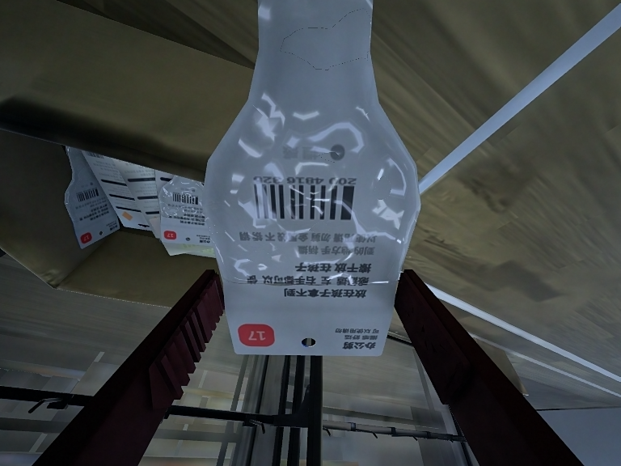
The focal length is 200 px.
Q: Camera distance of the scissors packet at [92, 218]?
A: About 0.372 m.
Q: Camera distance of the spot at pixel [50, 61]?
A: About 0.180 m.
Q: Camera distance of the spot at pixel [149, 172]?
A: About 0.333 m.
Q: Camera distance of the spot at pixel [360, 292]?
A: About 0.094 m.
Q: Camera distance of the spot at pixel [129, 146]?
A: About 0.170 m.
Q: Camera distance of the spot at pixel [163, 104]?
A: About 0.191 m.
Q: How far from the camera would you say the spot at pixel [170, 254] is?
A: About 0.413 m.
